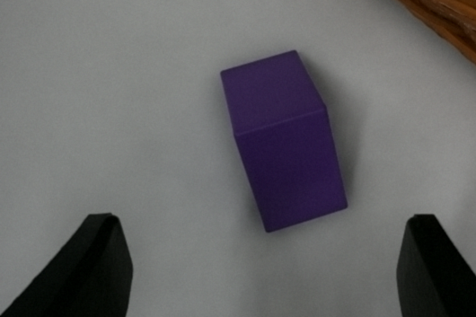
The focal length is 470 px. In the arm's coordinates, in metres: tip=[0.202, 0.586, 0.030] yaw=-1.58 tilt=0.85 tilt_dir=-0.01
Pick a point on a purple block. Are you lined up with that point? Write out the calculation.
Purple block: pixel (299, 128)
Going straight down, the gripper lands at: (271, 236)
Gap right in the image ~ 0.009 m
Gap up in the image ~ 0.032 m
Image right, in the arm's axes = (cos(yaw), sin(yaw)) = (cos(-1.58), sin(-1.58)) = (-0.009, -1.000)
Image up, in the arm's axes = (-sin(yaw), cos(yaw)) = (1.000, -0.009)
Move = gap right * image right + gap up * image up = 0.009 * (-0.009, -1.000) + 0.032 * (1.000, -0.009) = (0.032, -0.009) m
Target = tip + move = (0.202, 0.586) + (0.032, -0.009) = (0.234, 0.577) m
Length of the move = sqrt(0.032**2 + (-0.009)**2) = 0.033 m
Lined up (within 0.02 m)? 0.033 >= 0.02, so no
